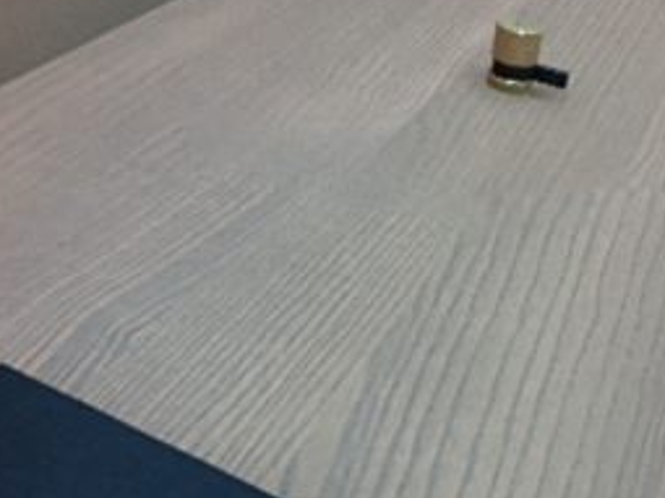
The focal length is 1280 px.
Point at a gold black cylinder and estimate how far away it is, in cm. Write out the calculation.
Pixel: (522, 69)
Edge pixels: (526, 24), (526, 93)
Apparent size = 93 - 24 = 69 px
Actual size ~ 4.0 cm
Distance = focal length * actual size / apparent size = 1280 * 4.0 / 69 = 74.2 cm
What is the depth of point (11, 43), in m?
0.65
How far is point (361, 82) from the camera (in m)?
0.73
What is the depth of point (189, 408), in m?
0.45
